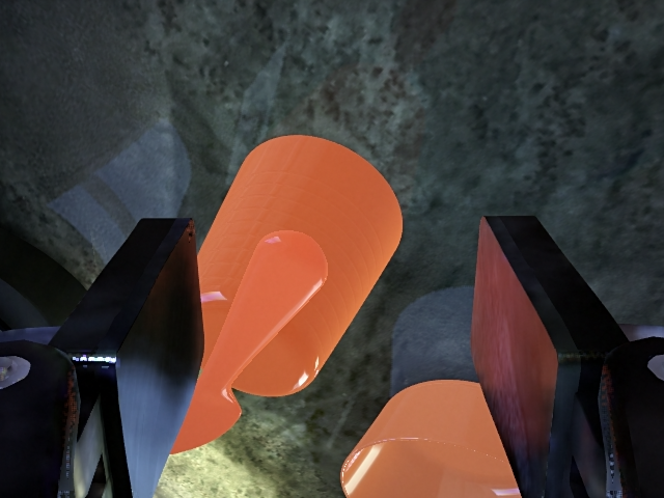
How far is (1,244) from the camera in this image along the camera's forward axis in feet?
1.325

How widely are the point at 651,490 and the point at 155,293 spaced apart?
0.053 m

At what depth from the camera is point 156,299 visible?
79mm

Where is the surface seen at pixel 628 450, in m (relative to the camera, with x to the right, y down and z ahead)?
(0.020, 0.013, 0.048)

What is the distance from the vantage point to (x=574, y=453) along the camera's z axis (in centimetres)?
6.6

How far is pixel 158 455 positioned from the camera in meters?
0.081

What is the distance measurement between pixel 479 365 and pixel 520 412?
20 mm

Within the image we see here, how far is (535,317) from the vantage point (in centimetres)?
7.2

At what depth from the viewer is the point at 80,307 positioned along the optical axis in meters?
0.073

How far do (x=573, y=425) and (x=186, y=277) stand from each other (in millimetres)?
51

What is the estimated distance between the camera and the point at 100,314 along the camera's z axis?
0.072 m

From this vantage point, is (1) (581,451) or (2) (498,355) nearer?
(1) (581,451)

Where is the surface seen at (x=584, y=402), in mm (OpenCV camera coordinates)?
(22, 13, 64)

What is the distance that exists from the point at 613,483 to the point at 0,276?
398 mm

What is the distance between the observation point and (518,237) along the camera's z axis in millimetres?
90

